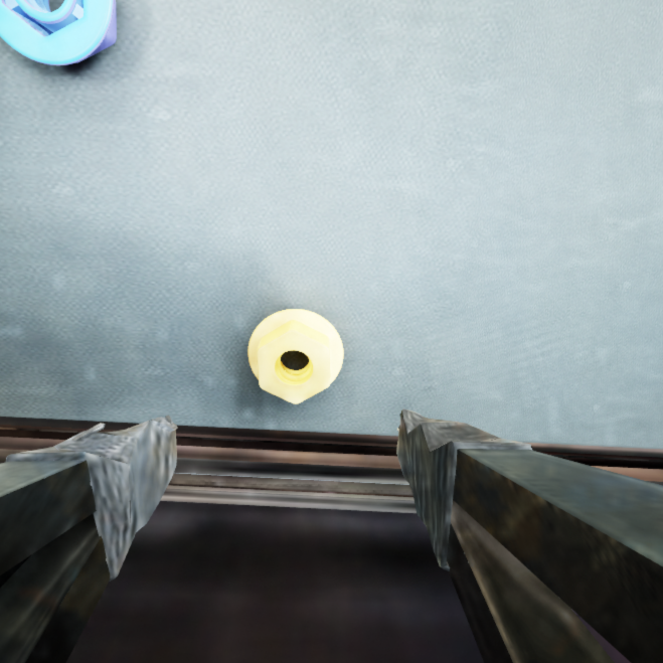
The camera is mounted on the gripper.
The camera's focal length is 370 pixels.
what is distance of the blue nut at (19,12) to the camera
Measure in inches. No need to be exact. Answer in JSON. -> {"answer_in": 3}
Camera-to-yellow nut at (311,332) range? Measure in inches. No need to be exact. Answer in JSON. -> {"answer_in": 5}
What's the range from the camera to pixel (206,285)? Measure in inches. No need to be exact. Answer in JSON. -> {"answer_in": 5}
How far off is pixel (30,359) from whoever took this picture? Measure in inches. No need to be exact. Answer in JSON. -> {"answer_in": 5}
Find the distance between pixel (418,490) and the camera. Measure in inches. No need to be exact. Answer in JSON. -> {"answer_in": 3}
